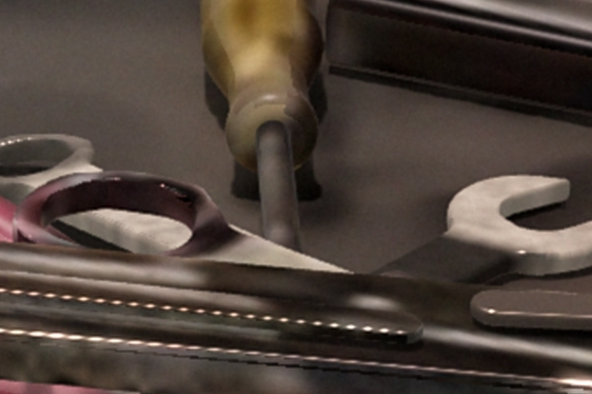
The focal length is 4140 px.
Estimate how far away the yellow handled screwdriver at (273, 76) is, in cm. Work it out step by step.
True size ≈ 1.8 cm
Endpoints: (214, 81), (316, 74)
Size in the image = √((316 - 214)² + (81 - 74)²) = 102 px
Depth = focal length · true size / size in the image = 4140 · 1.8 / 102 = 73.1 cm
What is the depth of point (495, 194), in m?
0.716
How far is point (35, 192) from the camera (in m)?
0.629
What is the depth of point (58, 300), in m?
0.554
